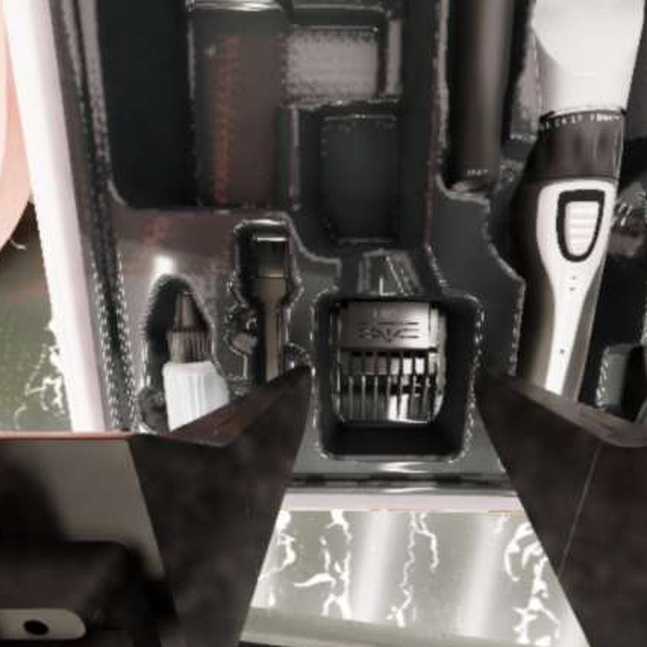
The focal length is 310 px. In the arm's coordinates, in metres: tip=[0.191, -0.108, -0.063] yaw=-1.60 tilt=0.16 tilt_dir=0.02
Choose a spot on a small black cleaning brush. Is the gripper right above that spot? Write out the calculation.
Small black cleaning brush: at (273, 287)
Going straight down, the gripper lands at: (389, 369)
Error right in the image ≈ -0.043 m
Error up in the image ≈ 0.032 m
Image right, in the arm's axes = (cos(yaw), sin(yaw)) = (cos(-1.60), sin(-1.60)) = (-0.029, -1.000)
Image up, in the arm's axes = (-sin(yaw), cos(yaw)) = (1.000, -0.029)
Move = error right · image right + error up · image up = -0.043 · (-0.029, -1.000) + 0.032 · (1.000, -0.029) = (0.033, 0.042) m
New position = tip + move = (0.191, -0.108) + (0.033, 0.042) = (0.224, -0.066) m
Distance to move = √(0.033² + 0.042²) = 0.053 m
Lined up (within 0.02 m)? 0.053 ≥ 0.02, so no
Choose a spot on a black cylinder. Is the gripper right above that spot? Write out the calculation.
Black cylinder: at (487, 5)
Going straight down, the gripper lands at: (389, 369)
Error right in the image ≈ 0.027 m
Error up in the image ≈ 0.119 m
Image right, in the arm's axes = (cos(yaw), sin(yaw)) = (cos(-1.60), sin(-1.60)) = (-0.029, -1.000)
Image up, in the arm's axes = (-sin(yaw), cos(yaw)) = (1.000, -0.029)
Move = error right · image right + error up · image up = 0.027 · (-0.029, -1.000) + 0.119 · (1.000, -0.029) = (0.118, -0.030) m
New position = tip + move = (0.191, -0.108) + (0.118, -0.030) = (0.309, -0.138) m
Distance to move = √(0.118² + (-0.030)²) = 0.122 m
Lined up (within 0.02 m)? 0.122 ≥ 0.02, so no
